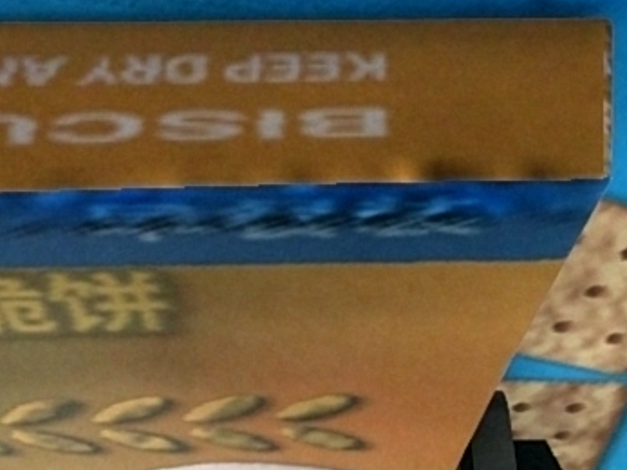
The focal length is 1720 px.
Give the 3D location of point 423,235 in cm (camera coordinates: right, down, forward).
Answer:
(0.9, 0.0, 15.1)

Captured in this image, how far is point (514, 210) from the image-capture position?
148mm

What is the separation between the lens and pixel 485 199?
0.481 ft

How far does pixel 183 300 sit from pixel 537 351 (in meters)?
0.07

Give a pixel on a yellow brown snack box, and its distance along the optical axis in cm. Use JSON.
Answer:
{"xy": [355, 293], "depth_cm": 16.0}

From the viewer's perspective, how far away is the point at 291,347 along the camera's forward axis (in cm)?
16.9

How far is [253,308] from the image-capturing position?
16.1 cm

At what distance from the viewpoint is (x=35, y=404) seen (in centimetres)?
17.7

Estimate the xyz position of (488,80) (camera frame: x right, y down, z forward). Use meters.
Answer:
(0.015, -0.013, 0.152)

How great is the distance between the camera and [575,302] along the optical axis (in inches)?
8.23

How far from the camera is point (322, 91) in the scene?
0.15 meters

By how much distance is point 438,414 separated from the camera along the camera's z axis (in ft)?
0.60
